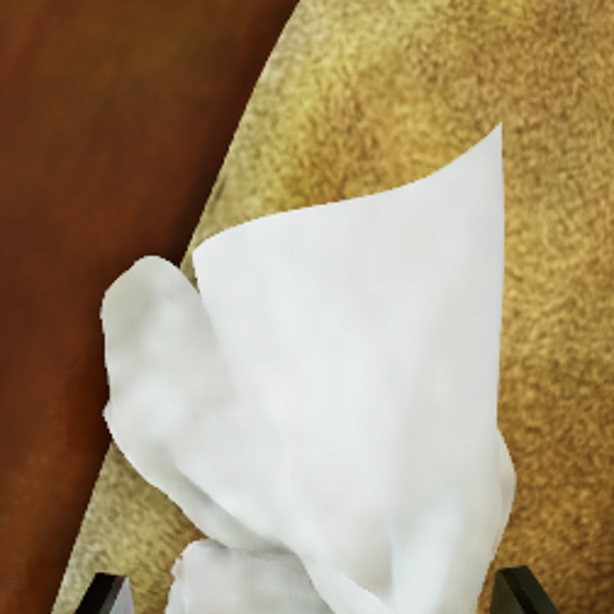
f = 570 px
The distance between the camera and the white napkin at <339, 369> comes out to 7 centimeters.
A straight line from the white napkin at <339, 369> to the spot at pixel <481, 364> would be 2 centimeters long.
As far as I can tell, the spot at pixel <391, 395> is 7 centimeters from the camera.
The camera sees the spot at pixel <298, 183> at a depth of 14 centimeters.
